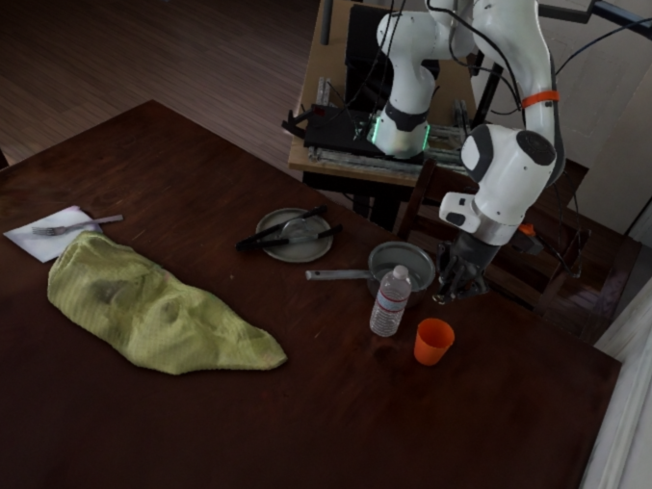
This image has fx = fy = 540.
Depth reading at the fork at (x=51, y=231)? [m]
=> 1.277 m
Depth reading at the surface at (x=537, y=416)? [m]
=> 1.086 m
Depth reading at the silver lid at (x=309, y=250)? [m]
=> 1.326 m
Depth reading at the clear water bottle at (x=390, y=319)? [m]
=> 1.124 m
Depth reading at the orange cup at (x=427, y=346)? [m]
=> 1.079 m
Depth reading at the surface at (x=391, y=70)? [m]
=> 1.604 m
